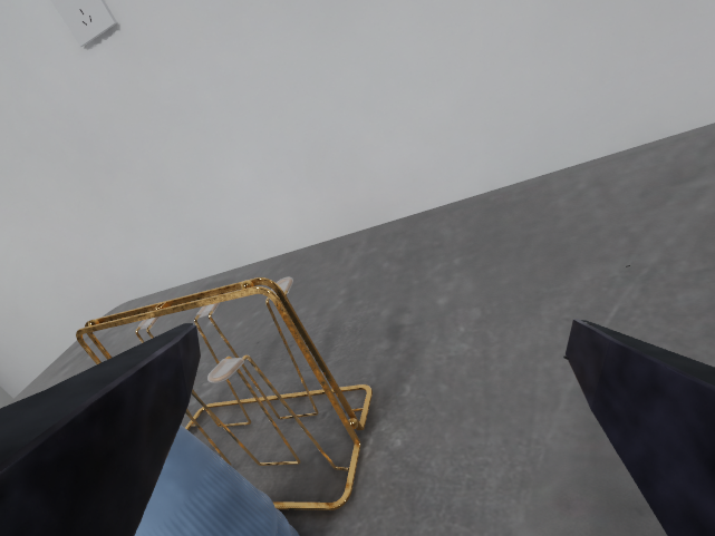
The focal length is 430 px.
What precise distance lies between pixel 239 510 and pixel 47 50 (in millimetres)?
848

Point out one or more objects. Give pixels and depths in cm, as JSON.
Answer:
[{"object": "gold cup rack", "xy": [297, 330], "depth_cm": 32.1}]

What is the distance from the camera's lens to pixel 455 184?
2.428 ft

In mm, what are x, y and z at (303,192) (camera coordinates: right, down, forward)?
(-99, -138, 796)

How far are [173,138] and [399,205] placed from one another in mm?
429

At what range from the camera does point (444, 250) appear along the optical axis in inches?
24.08

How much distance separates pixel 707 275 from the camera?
39.0 cm

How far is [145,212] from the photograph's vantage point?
34.70 inches

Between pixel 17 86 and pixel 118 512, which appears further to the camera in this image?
pixel 17 86

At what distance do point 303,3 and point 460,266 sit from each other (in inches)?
17.37

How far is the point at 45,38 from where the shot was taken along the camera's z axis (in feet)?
2.39

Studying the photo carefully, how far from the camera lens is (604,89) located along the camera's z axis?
0.63 meters

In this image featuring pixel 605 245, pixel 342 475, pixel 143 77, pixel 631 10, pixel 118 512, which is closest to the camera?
pixel 118 512

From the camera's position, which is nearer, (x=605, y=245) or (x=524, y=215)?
(x=605, y=245)

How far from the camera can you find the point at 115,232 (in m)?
0.92

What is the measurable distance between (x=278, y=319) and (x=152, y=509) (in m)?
0.41

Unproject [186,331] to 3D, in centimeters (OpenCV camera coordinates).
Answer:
(-3.7, 1.4, 9.3)

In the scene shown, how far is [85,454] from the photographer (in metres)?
0.06
